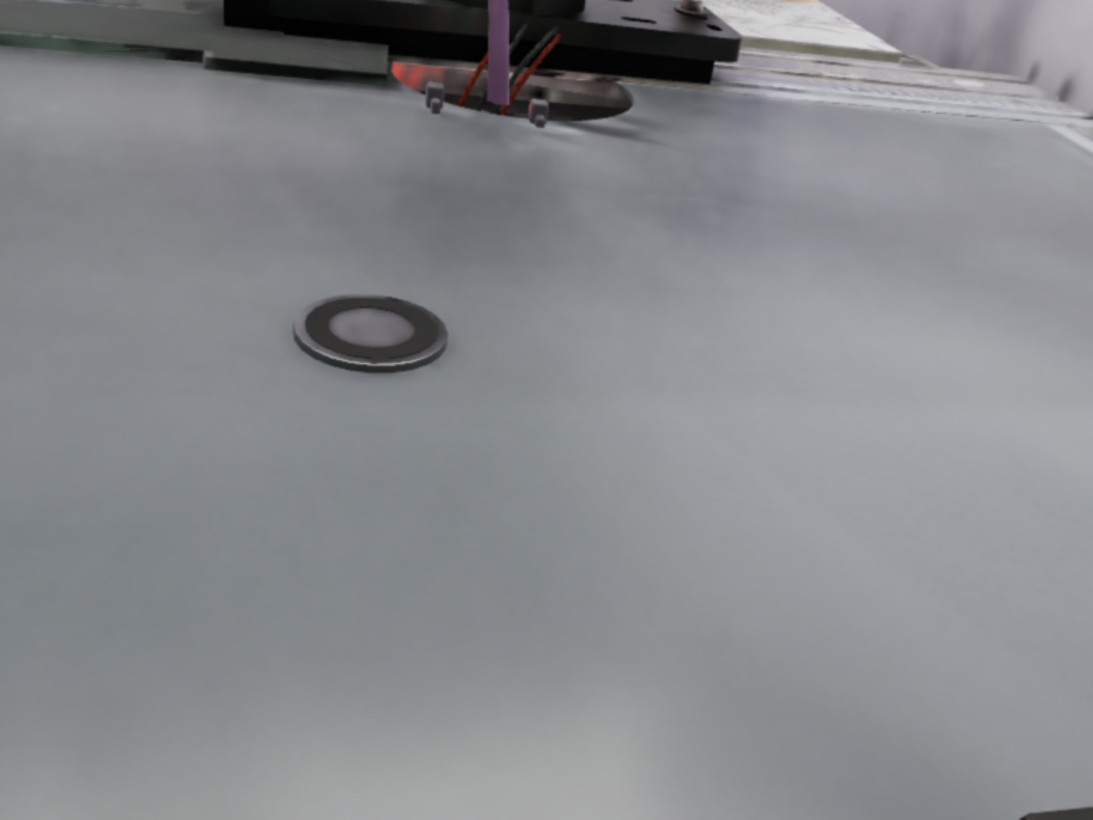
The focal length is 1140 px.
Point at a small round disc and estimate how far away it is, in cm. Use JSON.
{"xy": [332, 342], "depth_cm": 24.5}
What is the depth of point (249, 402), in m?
0.224
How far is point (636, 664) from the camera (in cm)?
17.7
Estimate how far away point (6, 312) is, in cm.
23.9
